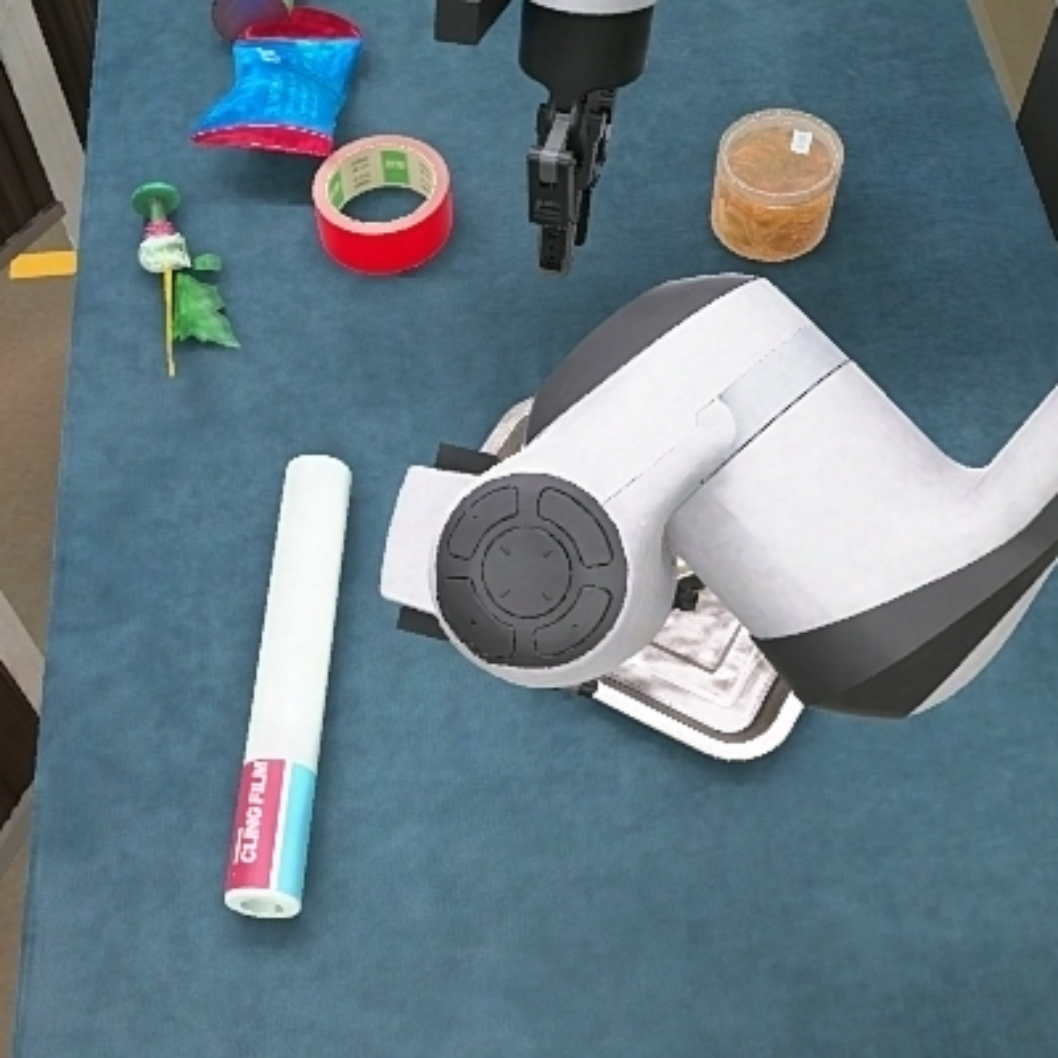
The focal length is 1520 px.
Measured end to end, the white roll seen at 289,733 is approximately 298 mm.
The red tape roll seen at 382,154 has a width of 98 mm.
In reality, the white roll seen at 289,733 is 42 mm wide.
